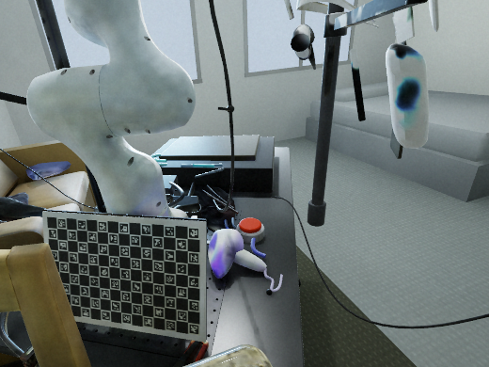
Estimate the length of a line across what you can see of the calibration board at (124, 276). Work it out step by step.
True size ≈ 20.2 cm
Edge pixels: (121, 328), (128, 214)
Apparent size = sqrt((128 - 121)^2 + (328 - 214)^2) = 114 px
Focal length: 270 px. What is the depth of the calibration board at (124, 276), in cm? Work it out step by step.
Depth = focal length * true size / apparent size = 270 * 20.2 / 114 = 47.8 cm
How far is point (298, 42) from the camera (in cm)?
54.2
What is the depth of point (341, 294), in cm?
141.0
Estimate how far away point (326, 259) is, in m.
1.646
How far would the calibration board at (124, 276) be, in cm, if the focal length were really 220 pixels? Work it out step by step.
Depth = focal length * true size / apparent size = 220 * 20.2 / 114 = 39.0 cm
